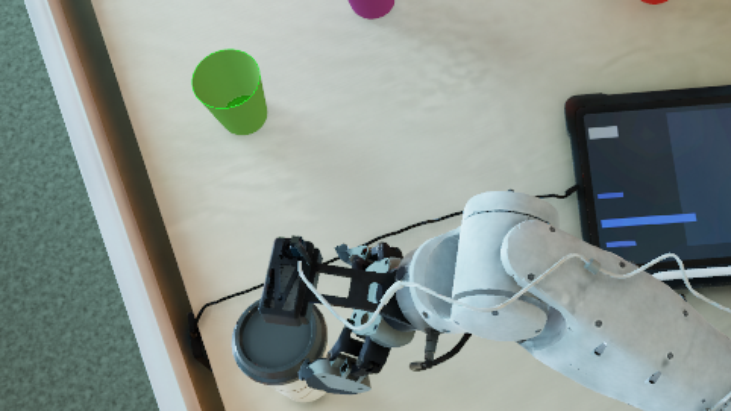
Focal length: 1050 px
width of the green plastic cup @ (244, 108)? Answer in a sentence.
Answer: Side to side, the width of the green plastic cup @ (244, 108) is about 100 millimetres.
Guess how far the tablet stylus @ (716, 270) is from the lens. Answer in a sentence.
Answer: The distance from the camera to the tablet stylus @ (716, 270) is 1150 millimetres.
